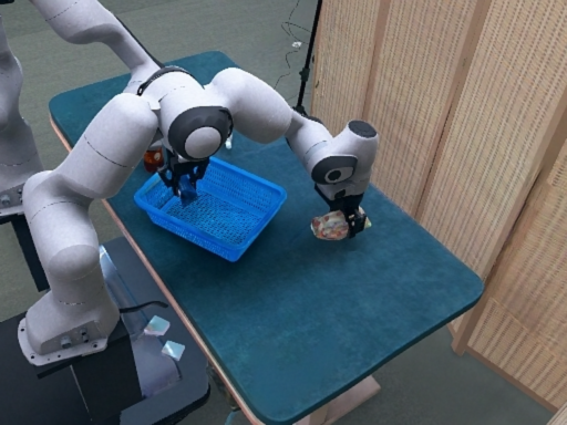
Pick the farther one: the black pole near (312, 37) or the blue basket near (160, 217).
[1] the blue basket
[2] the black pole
2
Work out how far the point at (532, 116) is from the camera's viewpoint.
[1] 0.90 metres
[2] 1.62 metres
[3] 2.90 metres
2
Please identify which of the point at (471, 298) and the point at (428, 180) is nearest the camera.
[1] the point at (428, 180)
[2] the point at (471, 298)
2
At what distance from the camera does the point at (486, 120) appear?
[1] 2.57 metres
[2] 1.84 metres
2
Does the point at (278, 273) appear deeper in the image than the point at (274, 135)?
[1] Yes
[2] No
1
